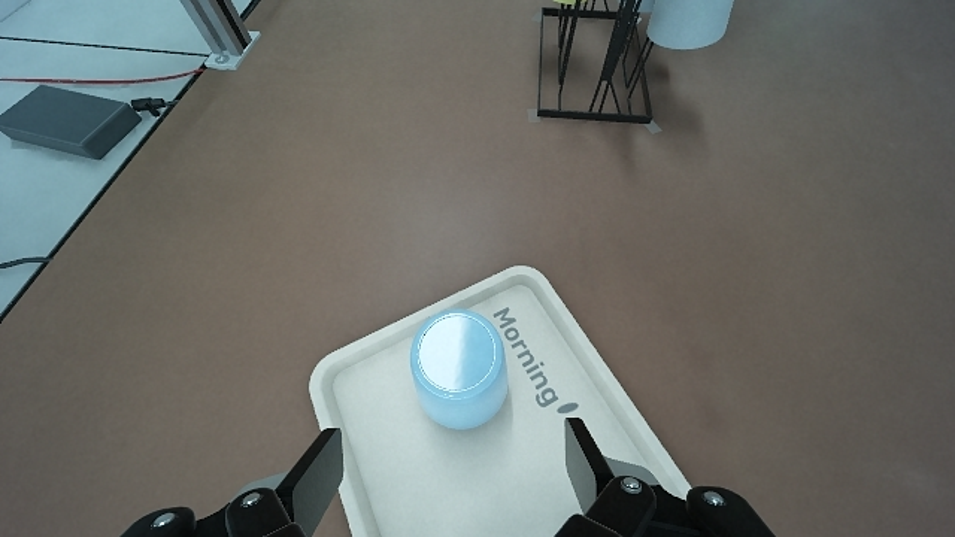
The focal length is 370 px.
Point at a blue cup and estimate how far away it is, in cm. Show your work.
Pixel: (458, 367)
Edge pixels: (413, 378), (505, 360)
Apparent size = √((505 − 413)² + (378 − 360)²) = 94 px
Actual size ≈ 5.6 cm
Distance = focal length × actual size ÷ apparent size = 370 × 5.6 ÷ 94 = 22.0 cm
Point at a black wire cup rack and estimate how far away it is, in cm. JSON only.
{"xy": [620, 46], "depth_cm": 36.8}
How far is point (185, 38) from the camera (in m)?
0.544
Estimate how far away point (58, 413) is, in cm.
28.7
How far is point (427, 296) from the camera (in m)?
0.334
